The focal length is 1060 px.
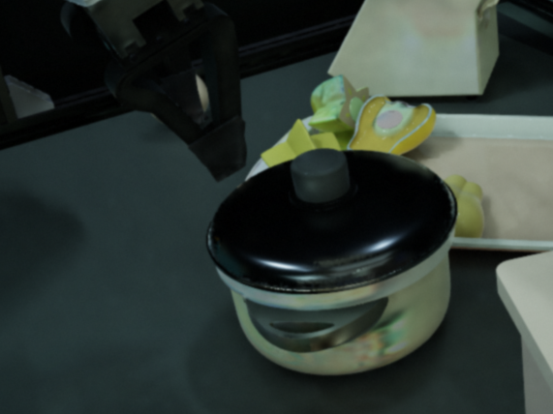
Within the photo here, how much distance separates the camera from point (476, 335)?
50.8 centimetres

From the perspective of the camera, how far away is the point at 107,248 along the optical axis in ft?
2.106

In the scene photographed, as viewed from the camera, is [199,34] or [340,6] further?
[340,6]

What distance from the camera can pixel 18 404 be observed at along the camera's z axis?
52.3 cm

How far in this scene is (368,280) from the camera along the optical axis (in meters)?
0.455

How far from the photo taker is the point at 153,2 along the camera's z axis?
0.370 metres

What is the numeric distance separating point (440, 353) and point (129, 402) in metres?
0.150

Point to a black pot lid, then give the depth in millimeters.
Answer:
[290,206], 493 millimeters

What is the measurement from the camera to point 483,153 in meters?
0.660

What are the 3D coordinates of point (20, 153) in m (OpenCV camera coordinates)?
(-0.188, -0.040, 0.785)

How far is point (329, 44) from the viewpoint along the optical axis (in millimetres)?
859

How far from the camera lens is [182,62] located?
497 mm

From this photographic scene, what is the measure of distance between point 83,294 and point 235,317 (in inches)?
3.89

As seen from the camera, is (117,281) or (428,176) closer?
(428,176)

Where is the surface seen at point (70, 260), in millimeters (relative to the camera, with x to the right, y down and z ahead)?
(-123, 32, 636)

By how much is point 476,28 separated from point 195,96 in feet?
0.888

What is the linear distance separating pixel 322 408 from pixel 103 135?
370 millimetres

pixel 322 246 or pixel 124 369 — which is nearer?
pixel 322 246
